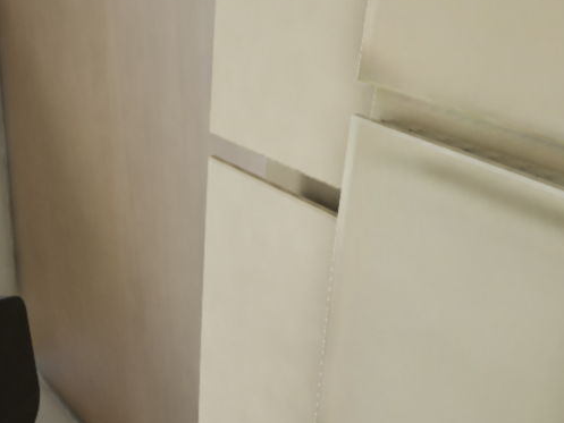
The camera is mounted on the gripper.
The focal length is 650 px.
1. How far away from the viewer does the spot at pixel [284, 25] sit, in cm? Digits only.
11.1
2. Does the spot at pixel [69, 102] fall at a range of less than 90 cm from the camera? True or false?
true
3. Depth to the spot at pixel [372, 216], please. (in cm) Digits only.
9.2
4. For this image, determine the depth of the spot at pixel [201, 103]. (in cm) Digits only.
27.4
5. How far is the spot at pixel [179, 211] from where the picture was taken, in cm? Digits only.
30.7
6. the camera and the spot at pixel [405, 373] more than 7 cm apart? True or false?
true
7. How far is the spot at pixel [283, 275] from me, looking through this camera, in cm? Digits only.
12.4
